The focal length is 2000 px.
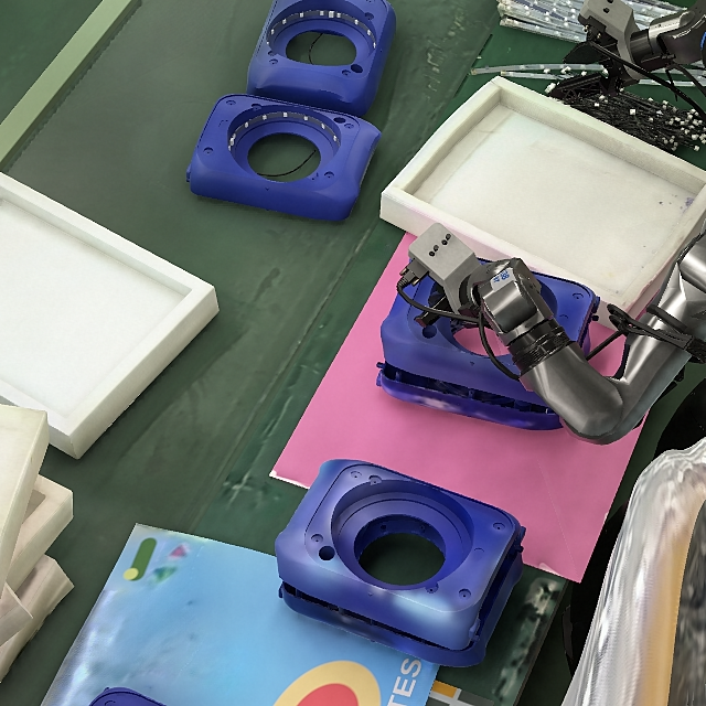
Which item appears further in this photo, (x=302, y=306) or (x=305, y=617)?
(x=302, y=306)

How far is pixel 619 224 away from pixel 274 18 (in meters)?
0.587

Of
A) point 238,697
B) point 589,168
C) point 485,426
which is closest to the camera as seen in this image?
point 238,697

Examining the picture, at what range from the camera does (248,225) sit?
8.379 ft

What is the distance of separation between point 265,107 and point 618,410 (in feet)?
2.699

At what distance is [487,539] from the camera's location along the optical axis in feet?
6.758

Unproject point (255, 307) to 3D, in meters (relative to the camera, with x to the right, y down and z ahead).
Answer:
(-0.120, -0.056, 2.457)

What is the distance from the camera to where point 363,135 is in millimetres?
2594

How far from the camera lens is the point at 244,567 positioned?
85.34 inches

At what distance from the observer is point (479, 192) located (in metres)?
2.558

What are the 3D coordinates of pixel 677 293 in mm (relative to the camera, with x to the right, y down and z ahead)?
(329, -60, 2028)

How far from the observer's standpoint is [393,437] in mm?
2302

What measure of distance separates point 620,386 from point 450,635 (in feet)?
0.999

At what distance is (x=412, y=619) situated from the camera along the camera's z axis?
201.6 centimetres

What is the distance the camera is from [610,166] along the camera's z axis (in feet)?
8.536

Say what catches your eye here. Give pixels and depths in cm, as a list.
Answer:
- blue housing (337,134): 261.9 cm

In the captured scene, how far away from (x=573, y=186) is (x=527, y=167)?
67mm

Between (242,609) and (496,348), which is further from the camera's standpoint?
(496,348)
